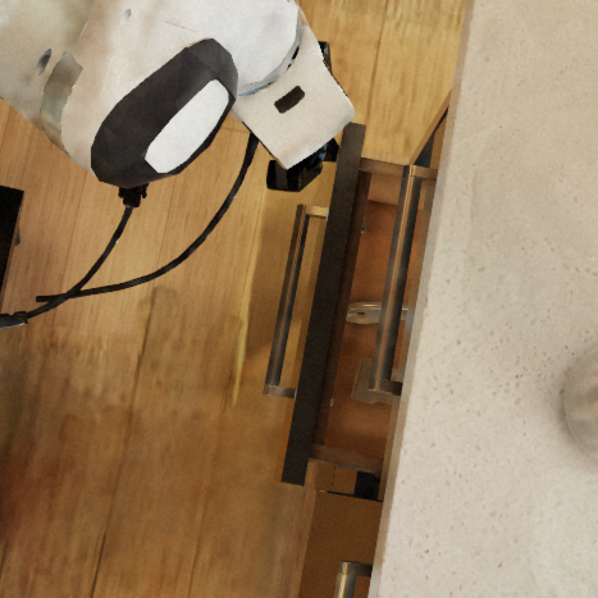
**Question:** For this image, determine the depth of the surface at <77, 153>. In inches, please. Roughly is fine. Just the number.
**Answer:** 25

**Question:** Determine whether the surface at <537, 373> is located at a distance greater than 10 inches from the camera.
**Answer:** Yes

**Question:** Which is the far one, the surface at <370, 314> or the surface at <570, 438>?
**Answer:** surface at <370, 314>

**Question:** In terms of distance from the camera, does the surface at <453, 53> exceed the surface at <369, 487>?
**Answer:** Yes

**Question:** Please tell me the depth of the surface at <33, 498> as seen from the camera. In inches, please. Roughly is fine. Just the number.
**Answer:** 60

